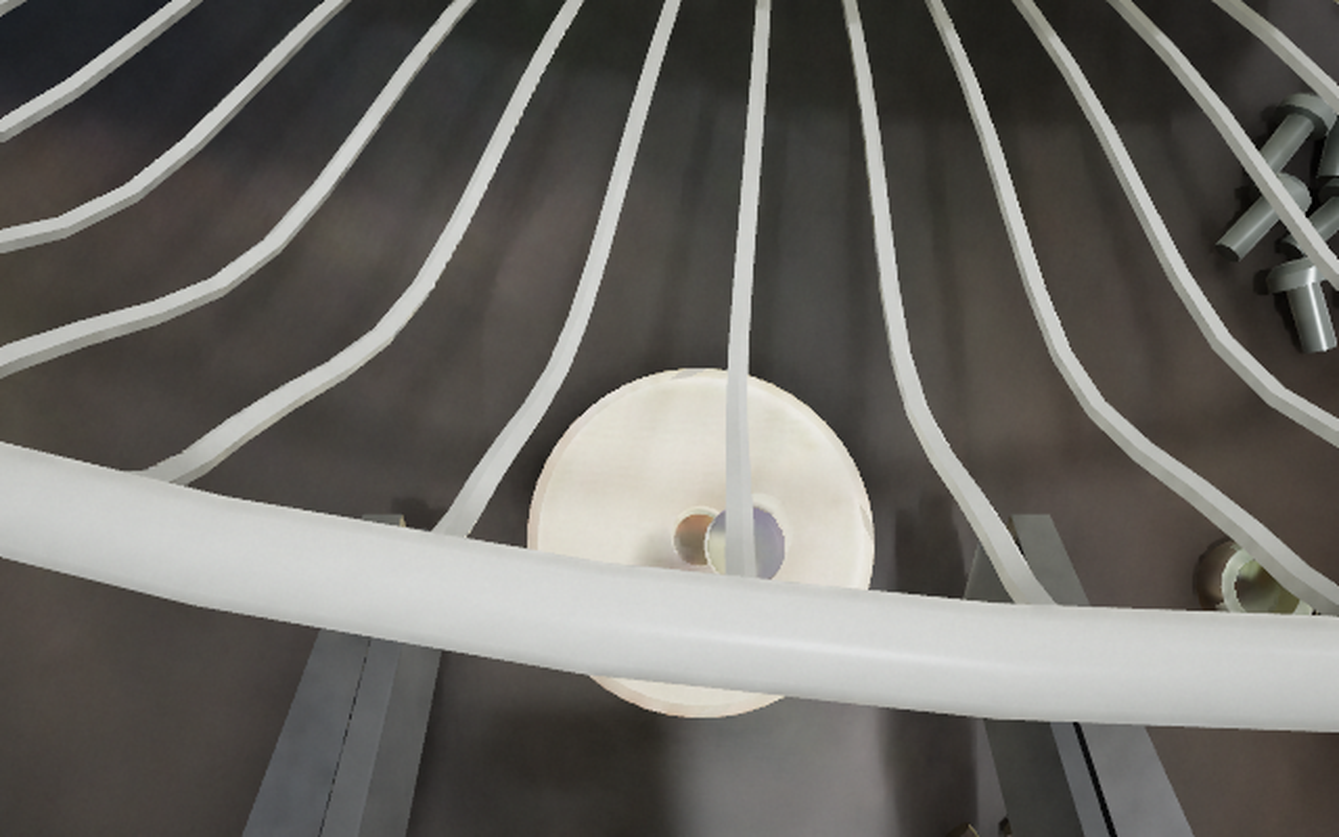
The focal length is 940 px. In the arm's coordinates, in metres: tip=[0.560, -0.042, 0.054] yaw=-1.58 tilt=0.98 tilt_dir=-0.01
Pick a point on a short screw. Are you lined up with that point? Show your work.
Short screw: at (1312, 329)
Spot straight below the gripper: (703, 566)
Error right in the image: about 0.081 m
Error up in the image: about 0.032 m
Image right, in the arm's axes = (cos(yaw), sin(yaw)) = (cos(-1.58), sin(-1.58)) = (-0.009, -1.000)
Image up, in the arm's axes = (-sin(yaw), cos(yaw)) = (1.000, -0.009)
Move = error right * image right + error up * image up = 0.081 * (-0.009, -1.000) + 0.032 * (1.000, -0.009) = (0.031, -0.081) m
Target = tip + move = (0.560, -0.042) + (0.031, -0.081) = (0.591, -0.123) m
Length of the move = sqrt(0.031^2 + (-0.081)^2) = 0.087 m
Lined up (within 0.02 m)? 0.087 >= 0.02, so no
